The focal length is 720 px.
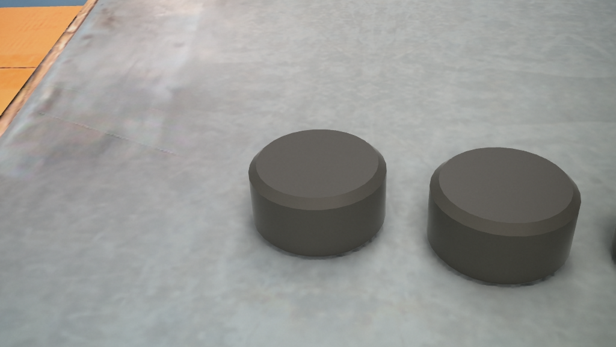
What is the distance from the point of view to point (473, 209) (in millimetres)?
314

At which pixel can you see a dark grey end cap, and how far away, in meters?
[528,225], 0.305 meters

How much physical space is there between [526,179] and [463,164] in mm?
30

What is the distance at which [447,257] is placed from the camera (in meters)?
0.330

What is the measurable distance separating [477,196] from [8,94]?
18.77 inches

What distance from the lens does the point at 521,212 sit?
31.1cm

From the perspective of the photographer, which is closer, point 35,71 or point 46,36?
point 35,71

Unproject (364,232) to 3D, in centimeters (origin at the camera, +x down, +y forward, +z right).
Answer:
(2.8, 34.2, 2.7)

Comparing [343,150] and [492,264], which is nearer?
[492,264]

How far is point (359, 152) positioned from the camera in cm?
35.6

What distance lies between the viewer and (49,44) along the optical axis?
728mm

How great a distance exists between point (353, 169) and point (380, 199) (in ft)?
0.064

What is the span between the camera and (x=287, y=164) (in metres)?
0.349

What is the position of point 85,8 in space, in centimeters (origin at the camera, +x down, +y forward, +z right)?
(-14.5, 62.9, -19.6)

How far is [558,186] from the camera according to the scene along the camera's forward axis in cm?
32.6

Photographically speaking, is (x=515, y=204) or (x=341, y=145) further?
(x=341, y=145)

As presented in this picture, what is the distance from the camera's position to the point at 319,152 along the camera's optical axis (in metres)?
0.357
